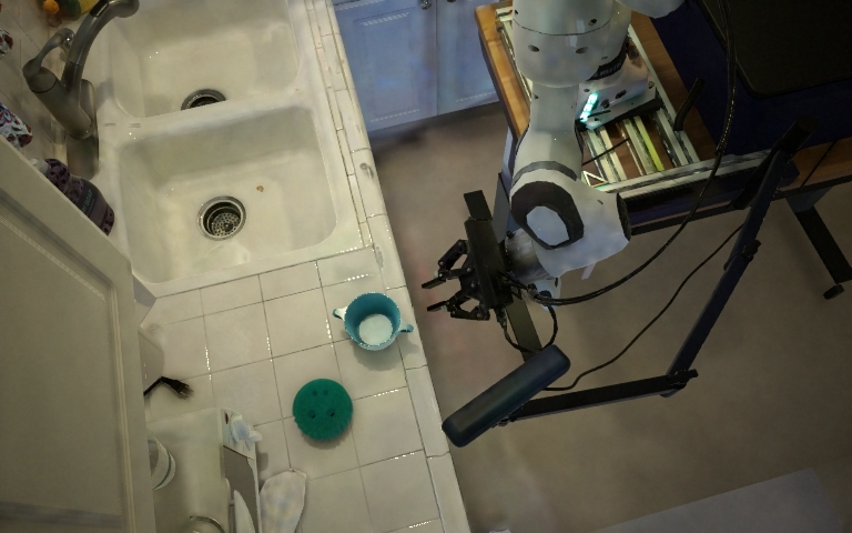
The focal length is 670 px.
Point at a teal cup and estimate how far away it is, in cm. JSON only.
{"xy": [363, 321], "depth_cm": 122.9}
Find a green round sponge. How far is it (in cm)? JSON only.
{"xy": [307, 401], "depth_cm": 113.6}
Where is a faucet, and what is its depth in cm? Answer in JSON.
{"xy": [73, 113], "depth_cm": 133.3}
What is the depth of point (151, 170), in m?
1.515
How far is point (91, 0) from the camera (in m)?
1.520
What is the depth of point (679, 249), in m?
2.270
